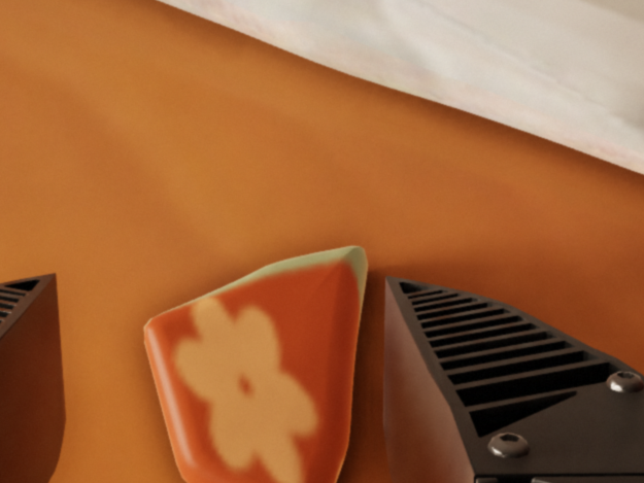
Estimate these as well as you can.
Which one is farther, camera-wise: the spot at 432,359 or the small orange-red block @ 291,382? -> The small orange-red block @ 291,382.
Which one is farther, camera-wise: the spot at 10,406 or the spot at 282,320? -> The spot at 282,320.
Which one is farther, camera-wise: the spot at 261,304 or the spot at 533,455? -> The spot at 261,304.
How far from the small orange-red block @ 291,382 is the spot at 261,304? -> 14mm.
